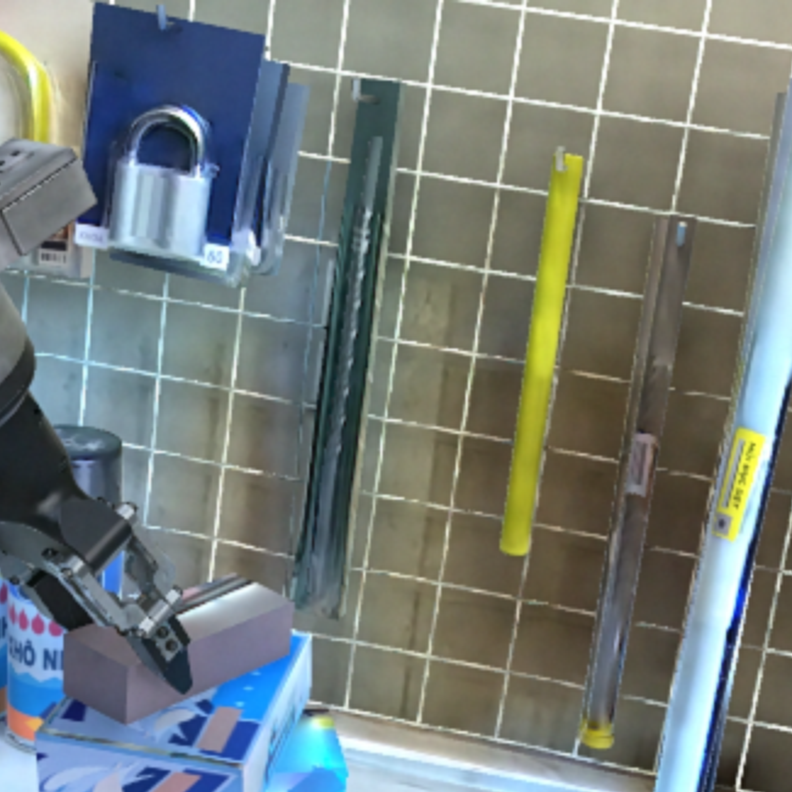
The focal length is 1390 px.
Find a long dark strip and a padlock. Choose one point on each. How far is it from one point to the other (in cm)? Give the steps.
Long dark strip: pixel (369, 203), depth ≈ 82.5 cm
Padlock: pixel (201, 115), depth ≈ 73.0 cm
Difference in the image plane ≈ 8.1 cm
Depth difference = 82.5 - 73.0 = 9.5 cm
Straight-line distance = √(difference in the image plane² + depth difference²) = √(8.1² + 9.5²) = 12.5 cm
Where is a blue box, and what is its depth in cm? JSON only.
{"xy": [208, 739], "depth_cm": 66.1}
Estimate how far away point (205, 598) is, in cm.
72.4
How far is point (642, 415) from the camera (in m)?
0.807
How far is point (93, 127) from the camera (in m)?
0.727
